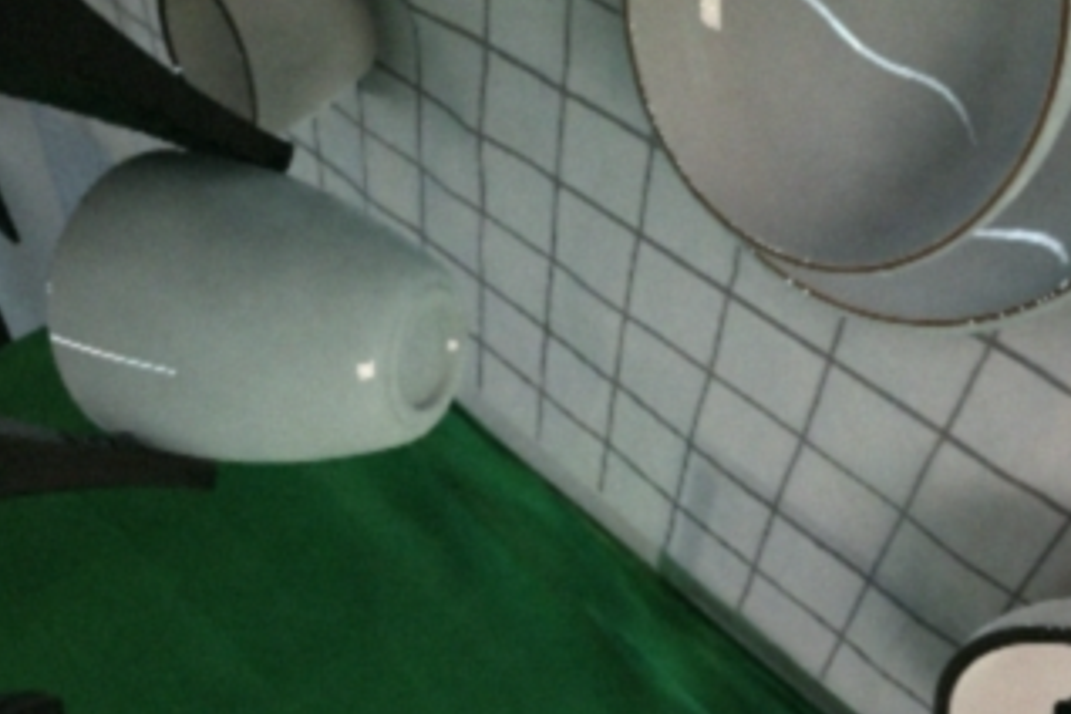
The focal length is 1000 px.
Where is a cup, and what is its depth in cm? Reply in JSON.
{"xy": [311, 31], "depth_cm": 42.2}
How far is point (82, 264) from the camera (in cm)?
21.2
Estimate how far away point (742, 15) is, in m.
0.282
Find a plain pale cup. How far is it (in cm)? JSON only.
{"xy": [311, 341], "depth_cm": 20.6}
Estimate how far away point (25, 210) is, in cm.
109.9
